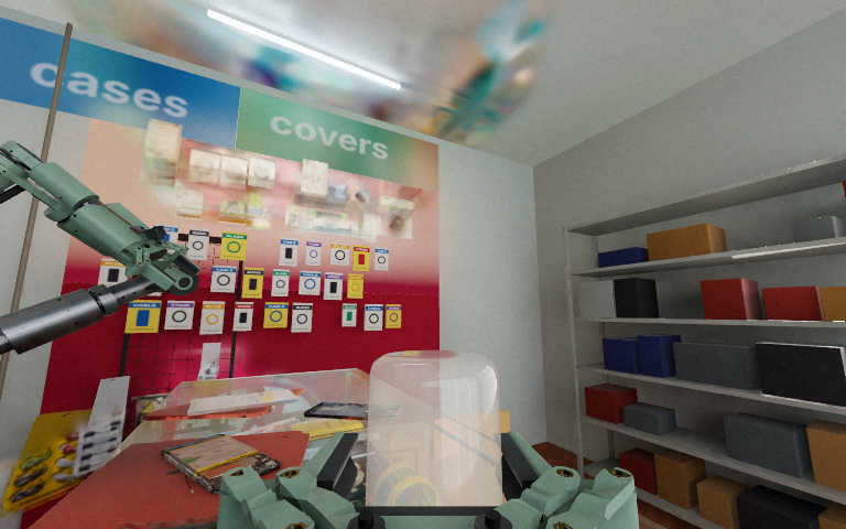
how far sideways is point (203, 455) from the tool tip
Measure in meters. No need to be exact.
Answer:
left by 0.27 meters
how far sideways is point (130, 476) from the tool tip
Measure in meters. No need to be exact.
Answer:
left by 0.32 meters
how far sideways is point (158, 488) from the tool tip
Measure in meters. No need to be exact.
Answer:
left by 0.27 meters
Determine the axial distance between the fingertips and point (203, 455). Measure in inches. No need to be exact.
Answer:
9 inches
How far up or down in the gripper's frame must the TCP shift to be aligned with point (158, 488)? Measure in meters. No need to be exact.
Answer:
down by 0.10 meters
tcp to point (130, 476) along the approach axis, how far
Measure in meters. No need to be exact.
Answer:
0.18 meters
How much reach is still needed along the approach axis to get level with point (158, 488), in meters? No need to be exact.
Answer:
0.16 meters
